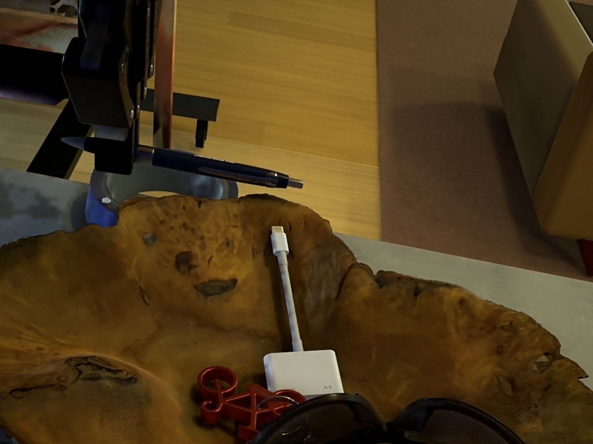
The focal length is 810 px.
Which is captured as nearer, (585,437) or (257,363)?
(585,437)

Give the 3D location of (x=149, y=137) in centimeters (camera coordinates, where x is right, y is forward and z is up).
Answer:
(-38.3, 211.3, 22.0)

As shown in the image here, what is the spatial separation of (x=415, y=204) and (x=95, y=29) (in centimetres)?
170.3

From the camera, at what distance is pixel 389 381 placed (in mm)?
420

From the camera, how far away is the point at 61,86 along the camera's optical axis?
2.483ft

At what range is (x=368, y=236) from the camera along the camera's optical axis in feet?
6.242

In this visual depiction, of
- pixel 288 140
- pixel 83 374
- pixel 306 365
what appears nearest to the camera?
pixel 83 374

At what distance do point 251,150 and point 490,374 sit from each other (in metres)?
1.768

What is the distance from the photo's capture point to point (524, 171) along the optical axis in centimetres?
205.5

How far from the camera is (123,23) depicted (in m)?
0.388

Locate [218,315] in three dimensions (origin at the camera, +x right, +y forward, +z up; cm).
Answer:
(-4.2, 43.5, -5.0)

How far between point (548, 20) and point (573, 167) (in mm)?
589

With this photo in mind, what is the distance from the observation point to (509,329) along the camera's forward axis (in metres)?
0.425

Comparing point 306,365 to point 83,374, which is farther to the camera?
point 306,365

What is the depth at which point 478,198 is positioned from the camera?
2.115m

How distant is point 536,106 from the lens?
6.723 ft

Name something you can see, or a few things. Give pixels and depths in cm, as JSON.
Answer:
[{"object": "white adapter", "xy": [312, 373], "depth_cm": 40.7}, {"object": "dark pen", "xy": [182, 161], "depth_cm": 47.2}]

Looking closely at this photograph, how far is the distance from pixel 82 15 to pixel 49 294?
13.9 centimetres
